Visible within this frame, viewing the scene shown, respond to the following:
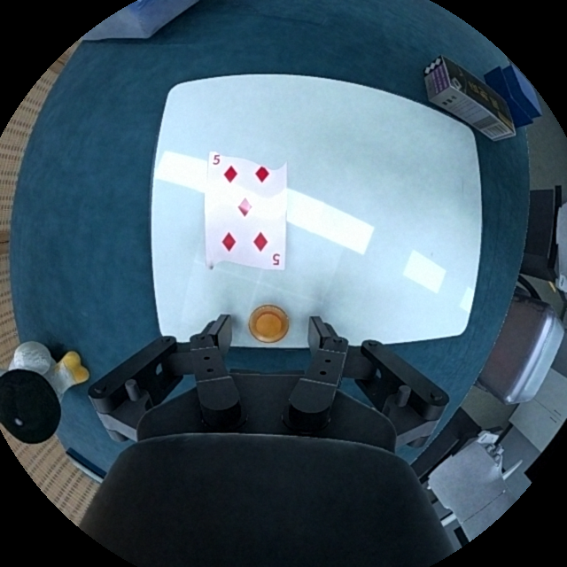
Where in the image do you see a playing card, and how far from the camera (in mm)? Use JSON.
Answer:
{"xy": [246, 189], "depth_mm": 139}

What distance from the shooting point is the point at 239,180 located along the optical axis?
0.450 feet

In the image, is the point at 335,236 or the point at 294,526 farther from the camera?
the point at 335,236

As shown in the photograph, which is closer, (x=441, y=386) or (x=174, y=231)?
(x=174, y=231)

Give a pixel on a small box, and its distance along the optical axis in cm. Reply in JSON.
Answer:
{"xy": [448, 97], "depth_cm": 10.8}

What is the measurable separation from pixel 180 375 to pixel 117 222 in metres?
0.139

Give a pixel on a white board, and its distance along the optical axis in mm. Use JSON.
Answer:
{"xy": [406, 265], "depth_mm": 156}

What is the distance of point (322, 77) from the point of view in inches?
4.73

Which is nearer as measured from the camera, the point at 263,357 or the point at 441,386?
the point at 263,357

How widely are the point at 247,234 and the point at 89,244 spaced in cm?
15.6

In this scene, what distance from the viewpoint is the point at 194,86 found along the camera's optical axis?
117 mm

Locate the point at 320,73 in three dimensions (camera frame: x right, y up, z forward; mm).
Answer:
(31, 178, 123)

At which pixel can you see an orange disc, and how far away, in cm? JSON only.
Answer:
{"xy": [268, 330], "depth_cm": 15.6}

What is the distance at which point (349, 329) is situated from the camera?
0.165 m

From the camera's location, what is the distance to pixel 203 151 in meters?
0.132

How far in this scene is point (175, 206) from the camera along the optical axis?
14.0 cm

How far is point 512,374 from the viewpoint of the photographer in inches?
8.50

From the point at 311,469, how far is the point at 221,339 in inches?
4.34

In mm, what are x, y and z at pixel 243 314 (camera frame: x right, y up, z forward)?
(-30, -23, 159)

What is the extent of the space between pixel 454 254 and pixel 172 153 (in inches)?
9.83

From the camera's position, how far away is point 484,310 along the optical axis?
0.580 ft
